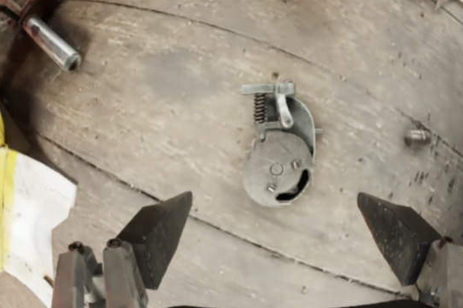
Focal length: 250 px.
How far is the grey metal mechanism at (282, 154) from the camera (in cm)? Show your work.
Actual size ≈ 9.6 cm
Endpoints: (282, 83), (282, 207)
Size in pixels = 207 - 83 = 124 px
Depth = focal length × actual size / size in pixels = 250 × 9.6 / 124 = 19.4 cm
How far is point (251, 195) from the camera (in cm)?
19.0
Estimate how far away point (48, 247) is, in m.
0.237
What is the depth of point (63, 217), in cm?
23.3
